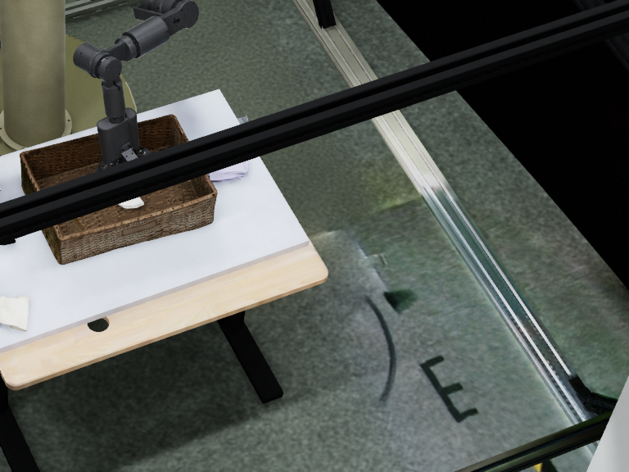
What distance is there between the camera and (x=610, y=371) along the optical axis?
200.21 inches

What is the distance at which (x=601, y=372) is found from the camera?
508.1 centimetres

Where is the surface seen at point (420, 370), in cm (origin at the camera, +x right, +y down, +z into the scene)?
(28.0, 35.6, 502.6)

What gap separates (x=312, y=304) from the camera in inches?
201.47

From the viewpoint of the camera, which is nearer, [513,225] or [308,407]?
[308,407]

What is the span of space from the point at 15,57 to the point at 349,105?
1.958 m

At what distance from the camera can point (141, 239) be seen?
441.2 cm

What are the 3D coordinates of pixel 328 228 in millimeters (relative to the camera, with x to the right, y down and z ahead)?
(40, -22, 5276)

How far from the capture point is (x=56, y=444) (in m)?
4.784

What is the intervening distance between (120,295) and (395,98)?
1.615 metres

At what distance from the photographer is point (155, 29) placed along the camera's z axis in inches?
169.93

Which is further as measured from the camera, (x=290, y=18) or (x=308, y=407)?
(x=290, y=18)

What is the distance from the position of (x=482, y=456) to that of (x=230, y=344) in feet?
2.360

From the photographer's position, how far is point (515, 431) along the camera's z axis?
4.943 meters

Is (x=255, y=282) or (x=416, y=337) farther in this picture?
(x=416, y=337)

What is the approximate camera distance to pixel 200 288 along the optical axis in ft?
14.410

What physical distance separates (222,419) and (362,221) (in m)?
0.762
